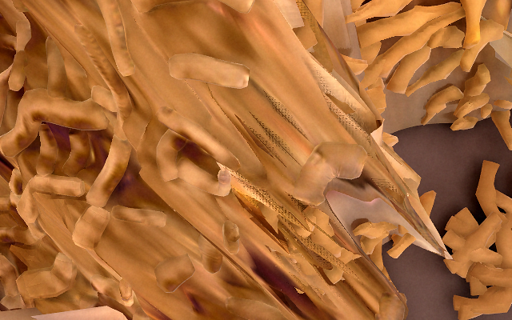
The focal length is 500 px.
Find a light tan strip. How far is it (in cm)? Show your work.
Location: (240, 74)
Endpoints: (168, 63), (248, 76)
Span in pixels = sqrt((248 - 168)**2 + (76 - 63)**2) = 81 px
Physical span ~ 3.8 cm
Distance = focal length * physical span / span in pixels = 500 * 3.8 / 81 = 23.5 cm
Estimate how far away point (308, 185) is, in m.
0.28
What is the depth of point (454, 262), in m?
0.39
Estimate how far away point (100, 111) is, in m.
0.29
